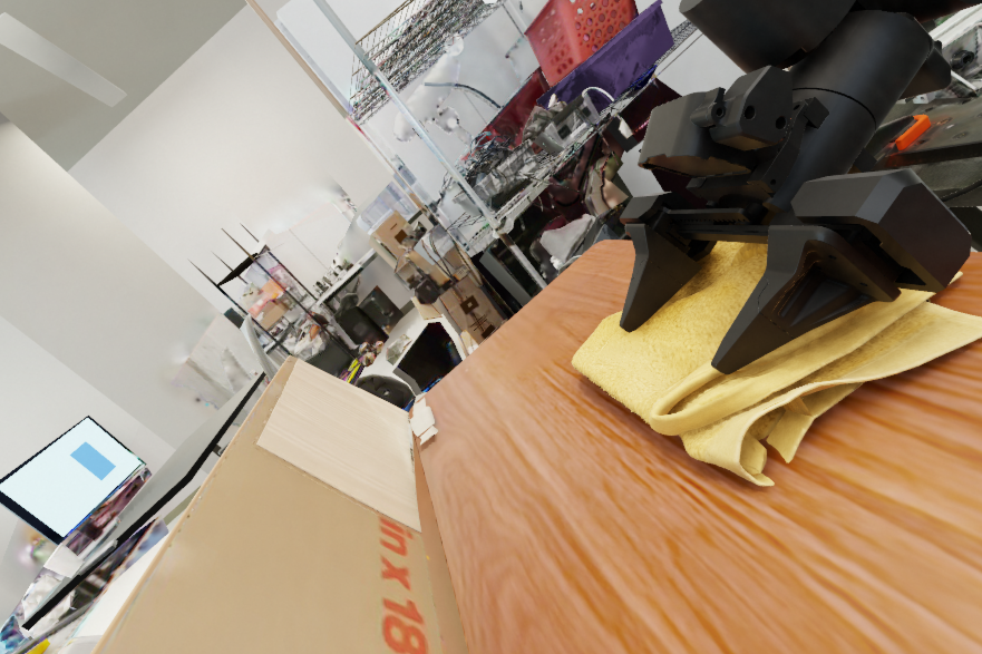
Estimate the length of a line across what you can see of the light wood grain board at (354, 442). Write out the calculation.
True size ≈ 14.9 cm
Edge pixels: (276, 403), (414, 472)
Size in pixels = √((414 - 276)² + (472 - 403)²) = 154 px
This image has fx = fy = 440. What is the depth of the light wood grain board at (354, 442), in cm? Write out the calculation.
Distance from the camera = focal length · true size / size in pixels = 440 · 14.9 / 154 = 42.6 cm
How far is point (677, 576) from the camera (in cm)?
20.0
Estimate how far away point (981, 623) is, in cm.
13.3
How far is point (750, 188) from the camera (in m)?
0.24
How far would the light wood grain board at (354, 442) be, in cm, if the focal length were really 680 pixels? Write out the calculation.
Distance from the camera = focal length · true size / size in pixels = 680 · 14.9 / 154 = 65.8 cm
